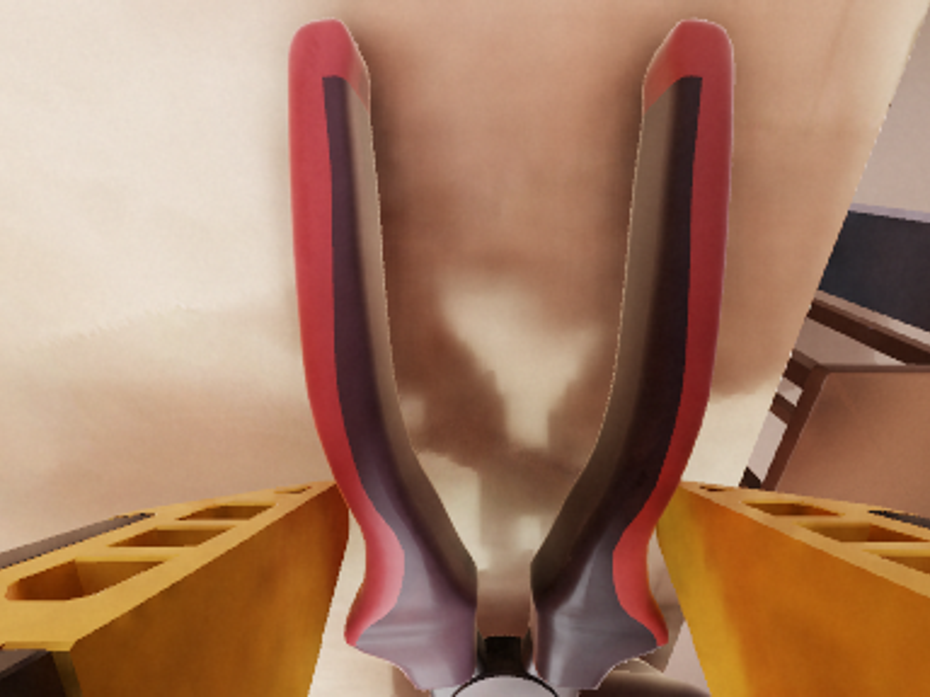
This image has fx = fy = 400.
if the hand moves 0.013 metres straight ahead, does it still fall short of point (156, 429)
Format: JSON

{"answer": true}

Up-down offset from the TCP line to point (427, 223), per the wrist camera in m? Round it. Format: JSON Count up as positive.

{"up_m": 0.06}

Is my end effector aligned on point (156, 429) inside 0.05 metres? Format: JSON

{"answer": false}

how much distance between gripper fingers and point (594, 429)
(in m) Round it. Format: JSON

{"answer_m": 0.04}

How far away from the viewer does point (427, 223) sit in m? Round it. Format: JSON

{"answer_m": 0.09}

